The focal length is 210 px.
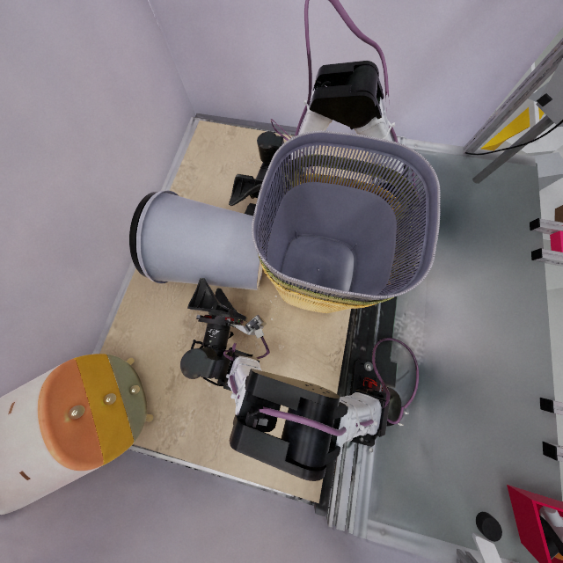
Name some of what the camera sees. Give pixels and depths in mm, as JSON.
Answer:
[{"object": "yellow basket", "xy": [332, 303], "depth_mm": 356}, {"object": "grey container", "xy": [306, 223], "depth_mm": 556}, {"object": "multicoloured rounded cylinder", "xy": [74, 428], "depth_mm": 394}]

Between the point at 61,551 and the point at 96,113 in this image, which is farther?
the point at 96,113

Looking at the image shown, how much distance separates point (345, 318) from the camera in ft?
2.101

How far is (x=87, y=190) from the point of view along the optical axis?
535 millimetres

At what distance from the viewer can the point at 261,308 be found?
2.149 feet

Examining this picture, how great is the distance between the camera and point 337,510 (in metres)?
0.529

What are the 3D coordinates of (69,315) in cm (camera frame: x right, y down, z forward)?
(-55.5, 8.9, 56.1)

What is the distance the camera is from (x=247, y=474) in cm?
54.8

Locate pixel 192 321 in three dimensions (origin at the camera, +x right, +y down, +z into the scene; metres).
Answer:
(-0.272, 0.122, 0.651)

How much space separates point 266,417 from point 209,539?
0.360 m

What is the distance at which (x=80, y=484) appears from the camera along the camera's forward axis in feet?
1.583

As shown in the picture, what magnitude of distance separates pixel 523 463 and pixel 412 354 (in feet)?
1.172

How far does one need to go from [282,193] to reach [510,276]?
0.752 m

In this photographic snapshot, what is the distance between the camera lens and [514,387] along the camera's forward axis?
576 mm

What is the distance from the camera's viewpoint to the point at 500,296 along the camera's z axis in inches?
25.09

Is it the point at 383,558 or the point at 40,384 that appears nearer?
the point at 40,384

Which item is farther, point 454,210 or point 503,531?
point 454,210

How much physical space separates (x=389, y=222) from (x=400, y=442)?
557mm
